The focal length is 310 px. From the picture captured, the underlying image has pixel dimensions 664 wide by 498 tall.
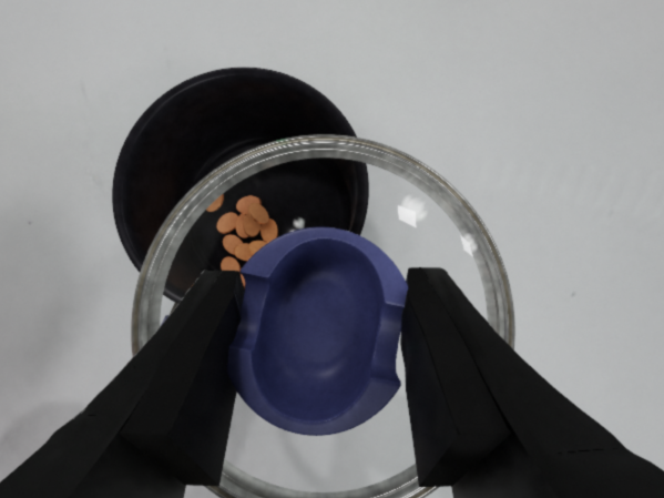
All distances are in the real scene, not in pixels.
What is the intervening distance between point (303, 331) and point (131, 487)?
0.184 feet

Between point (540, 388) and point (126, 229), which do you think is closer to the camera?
point (540, 388)

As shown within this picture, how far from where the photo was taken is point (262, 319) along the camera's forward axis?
9.8 cm

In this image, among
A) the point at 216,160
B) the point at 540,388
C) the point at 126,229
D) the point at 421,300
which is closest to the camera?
the point at 540,388

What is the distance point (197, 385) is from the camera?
0.070 meters

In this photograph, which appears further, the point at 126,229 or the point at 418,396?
the point at 126,229

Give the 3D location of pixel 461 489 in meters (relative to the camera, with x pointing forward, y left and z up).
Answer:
(0.076, -0.032, -0.060)

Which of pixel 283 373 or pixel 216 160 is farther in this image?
pixel 216 160

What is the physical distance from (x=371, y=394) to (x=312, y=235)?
0.049m

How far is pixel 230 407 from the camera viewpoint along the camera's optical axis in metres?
0.091

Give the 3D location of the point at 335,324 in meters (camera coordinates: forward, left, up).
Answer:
(0.105, -0.001, -0.026)

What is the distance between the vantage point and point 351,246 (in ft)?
0.308

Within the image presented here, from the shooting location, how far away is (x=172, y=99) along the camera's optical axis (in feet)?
0.680

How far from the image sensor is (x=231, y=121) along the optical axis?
25.8 cm

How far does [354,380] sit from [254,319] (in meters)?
0.037

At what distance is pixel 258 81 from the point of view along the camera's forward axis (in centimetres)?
21.2

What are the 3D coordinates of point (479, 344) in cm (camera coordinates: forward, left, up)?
(7.3, -3.5, -2.3)

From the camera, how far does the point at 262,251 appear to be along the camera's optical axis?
3.66 inches

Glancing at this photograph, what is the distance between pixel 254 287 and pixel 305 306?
0.063 ft

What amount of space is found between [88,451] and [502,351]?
0.278ft

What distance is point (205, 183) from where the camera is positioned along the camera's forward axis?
0.462ft

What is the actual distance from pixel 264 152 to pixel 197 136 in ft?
0.472

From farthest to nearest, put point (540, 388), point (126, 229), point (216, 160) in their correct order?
point (216, 160), point (126, 229), point (540, 388)
